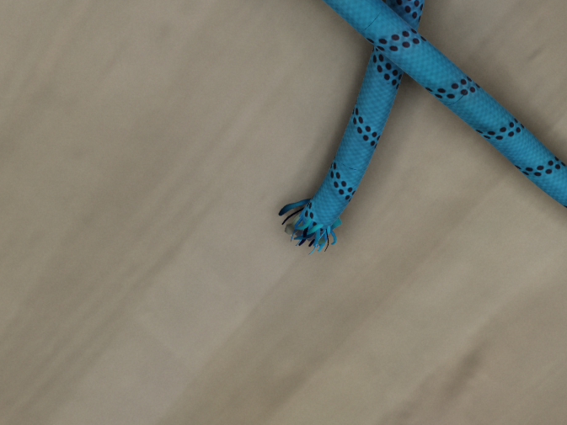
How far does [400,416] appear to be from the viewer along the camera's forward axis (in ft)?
1.498

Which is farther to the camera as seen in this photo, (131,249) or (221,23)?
(131,249)

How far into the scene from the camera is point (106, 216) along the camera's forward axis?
0.404m

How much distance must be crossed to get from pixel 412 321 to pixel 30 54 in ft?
0.627

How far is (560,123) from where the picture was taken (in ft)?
1.180

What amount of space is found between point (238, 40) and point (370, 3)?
5.9 centimetres

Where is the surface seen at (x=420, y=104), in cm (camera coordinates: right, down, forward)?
(5.1, -4.0, 36.1)

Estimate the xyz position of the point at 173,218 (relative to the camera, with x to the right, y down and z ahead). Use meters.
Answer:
(-0.045, 0.002, 0.402)

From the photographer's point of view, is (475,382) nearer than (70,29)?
No

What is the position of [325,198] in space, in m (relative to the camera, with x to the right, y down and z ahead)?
(0.016, -0.005, 0.374)

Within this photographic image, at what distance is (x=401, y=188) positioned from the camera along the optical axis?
0.383 metres

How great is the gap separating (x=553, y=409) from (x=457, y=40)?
0.630ft

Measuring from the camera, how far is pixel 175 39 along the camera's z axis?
0.355 metres

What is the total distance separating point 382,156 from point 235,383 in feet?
0.464

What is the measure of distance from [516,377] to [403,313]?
0.063 meters

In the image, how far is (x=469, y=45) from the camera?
34.5 cm

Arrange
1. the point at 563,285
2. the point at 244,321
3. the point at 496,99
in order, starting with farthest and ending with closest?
the point at 244,321 → the point at 563,285 → the point at 496,99

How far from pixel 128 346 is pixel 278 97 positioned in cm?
14.9

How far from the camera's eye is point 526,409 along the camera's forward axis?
1.465 ft

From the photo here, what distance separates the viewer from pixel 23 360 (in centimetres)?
45.8

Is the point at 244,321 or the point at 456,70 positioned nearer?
the point at 456,70

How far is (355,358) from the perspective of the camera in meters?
0.438

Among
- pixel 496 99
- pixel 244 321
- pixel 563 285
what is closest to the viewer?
pixel 496 99
